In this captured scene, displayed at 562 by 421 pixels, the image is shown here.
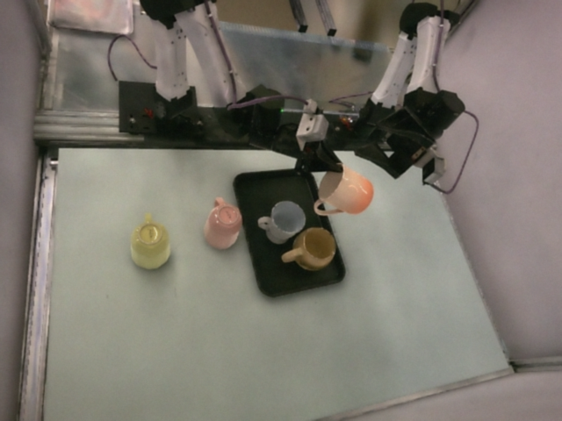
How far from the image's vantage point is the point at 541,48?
3.084 ft

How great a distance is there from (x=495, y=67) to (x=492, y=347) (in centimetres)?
80.3

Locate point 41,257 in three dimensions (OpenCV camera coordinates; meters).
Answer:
(-0.535, 0.105, 0.810)

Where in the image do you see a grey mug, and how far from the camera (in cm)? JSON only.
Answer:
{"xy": [293, 215], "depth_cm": 91.9}

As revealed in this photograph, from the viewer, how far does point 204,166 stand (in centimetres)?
98.1

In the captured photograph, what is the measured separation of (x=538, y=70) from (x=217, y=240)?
939 mm

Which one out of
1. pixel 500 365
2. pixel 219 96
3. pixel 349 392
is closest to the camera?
pixel 219 96

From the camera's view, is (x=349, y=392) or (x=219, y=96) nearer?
(x=219, y=96)

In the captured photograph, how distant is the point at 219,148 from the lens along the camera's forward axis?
1.04 meters

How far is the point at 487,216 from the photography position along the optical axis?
1.11 m

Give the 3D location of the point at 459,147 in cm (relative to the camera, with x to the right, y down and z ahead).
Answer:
(59.2, -20.8, 119.9)

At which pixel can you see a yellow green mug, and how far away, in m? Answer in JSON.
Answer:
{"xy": [154, 246], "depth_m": 0.739}

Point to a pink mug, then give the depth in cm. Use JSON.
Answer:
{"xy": [223, 229], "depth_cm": 80.9}

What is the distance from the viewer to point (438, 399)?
2.742 feet

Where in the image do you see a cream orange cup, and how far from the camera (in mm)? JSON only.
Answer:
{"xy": [339, 189], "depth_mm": 732}

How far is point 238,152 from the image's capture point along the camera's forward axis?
1.03 m

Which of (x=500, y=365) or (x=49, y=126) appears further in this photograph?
(x=500, y=365)

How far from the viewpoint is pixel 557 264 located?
922 mm

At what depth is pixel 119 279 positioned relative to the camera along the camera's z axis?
2.609ft

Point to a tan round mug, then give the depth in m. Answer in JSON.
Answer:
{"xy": [318, 254], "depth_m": 0.953}

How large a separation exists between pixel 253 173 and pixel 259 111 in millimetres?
326

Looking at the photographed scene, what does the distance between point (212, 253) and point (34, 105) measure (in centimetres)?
57.7
